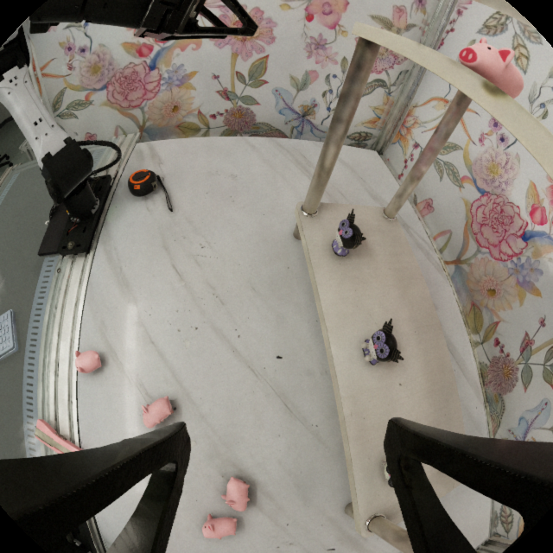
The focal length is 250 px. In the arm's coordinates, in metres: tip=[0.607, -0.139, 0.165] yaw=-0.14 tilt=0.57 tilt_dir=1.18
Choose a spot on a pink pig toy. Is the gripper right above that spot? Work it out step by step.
Pink pig toy: at (217, 530)
Spot straight below the gripper: (248, 410)
Offset right in the image ≈ -0.039 m
Offset up in the image ≈ -0.167 m
Image right, in the arm's axes = (cos(yaw), sin(yaw)) = (cos(-0.14), sin(-0.14)) = (0.990, -0.140)
Image up, in the arm's axes = (-sin(yaw), cos(yaw)) = (0.140, 0.990)
Move = offset right × image right + offset up × image up = -0.039 × (0.990, -0.140) + (-0.167) × (0.140, 0.990) = (-0.062, -0.160) m
Target = tip + move = (0.607, -0.139) + (-0.062, -0.160) = (0.545, -0.299) m
Length of the move = √((-0.062)² + (-0.160)²) = 0.172 m
Lined up (within 0.02 m)? 0.172 ≥ 0.02, so no
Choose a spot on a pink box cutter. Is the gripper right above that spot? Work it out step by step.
Pink box cutter: at (50, 434)
Spot straight below the gripper: (248, 410)
Offset right in the image ≈ -0.289 m
Offset up in the image ≈ -0.089 m
Image right, in the arm's axes = (cos(yaw), sin(yaw)) = (cos(-0.14), sin(-0.14)) = (0.990, -0.140)
Image up, in the arm's axes = (-sin(yaw), cos(yaw)) = (0.140, 0.990)
Move = offset right × image right + offset up × image up = -0.289 × (0.990, -0.140) + (-0.089) × (0.140, 0.990) = (-0.299, -0.048) m
Target = tip + move = (0.607, -0.139) + (-0.299, -0.048) = (0.308, -0.187) m
Length of the move = √((-0.299)² + (-0.048)²) = 0.303 m
Lined up (within 0.02 m)? 0.303 ≥ 0.02, so no
